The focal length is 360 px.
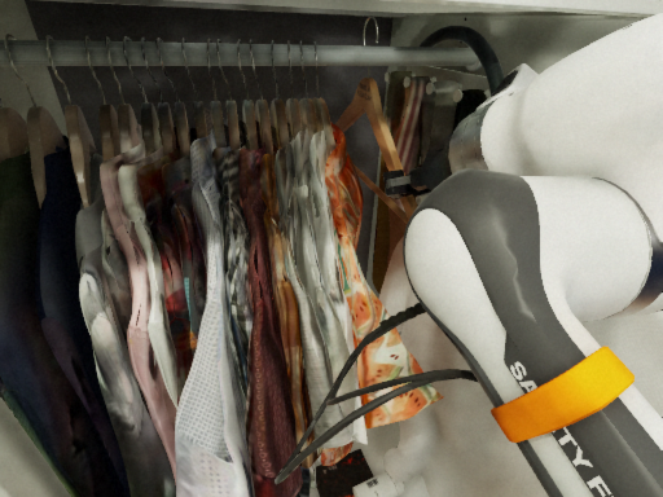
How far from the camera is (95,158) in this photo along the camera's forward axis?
44.2 cm

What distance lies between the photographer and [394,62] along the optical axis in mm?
527

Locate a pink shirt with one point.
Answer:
(141, 344)

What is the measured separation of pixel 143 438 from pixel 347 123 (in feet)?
1.837

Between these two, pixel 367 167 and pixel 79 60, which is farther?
pixel 367 167

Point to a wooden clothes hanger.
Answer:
(368, 105)

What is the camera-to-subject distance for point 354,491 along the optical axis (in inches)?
33.54

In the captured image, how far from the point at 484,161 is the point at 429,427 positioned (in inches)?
23.13

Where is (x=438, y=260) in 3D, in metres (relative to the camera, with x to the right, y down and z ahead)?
(0.059, 0.007, 0.200)

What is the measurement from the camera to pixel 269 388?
37.5 cm

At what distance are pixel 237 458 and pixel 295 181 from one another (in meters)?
0.322

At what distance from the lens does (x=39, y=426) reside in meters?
0.356

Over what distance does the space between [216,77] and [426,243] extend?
671 millimetres

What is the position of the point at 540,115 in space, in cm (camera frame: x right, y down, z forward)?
(13.3, -8.5, 23.1)

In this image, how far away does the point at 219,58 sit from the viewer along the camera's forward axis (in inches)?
17.10

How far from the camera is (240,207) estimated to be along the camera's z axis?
16.76 inches

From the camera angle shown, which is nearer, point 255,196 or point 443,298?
point 443,298

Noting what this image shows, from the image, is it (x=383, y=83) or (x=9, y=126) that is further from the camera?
(x=383, y=83)

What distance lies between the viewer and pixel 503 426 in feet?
0.587

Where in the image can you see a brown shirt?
(286, 330)
